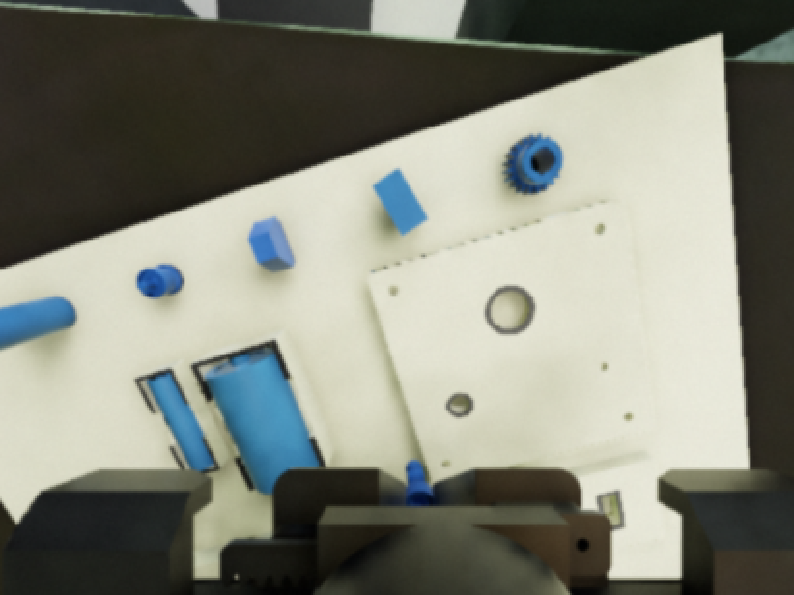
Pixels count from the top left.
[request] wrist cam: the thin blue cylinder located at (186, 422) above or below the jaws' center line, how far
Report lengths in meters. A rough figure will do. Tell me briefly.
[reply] A correction of 0.03 meters up.
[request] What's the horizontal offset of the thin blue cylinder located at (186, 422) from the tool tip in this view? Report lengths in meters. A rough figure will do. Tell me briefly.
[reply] 0.11 meters to the left, more or less.
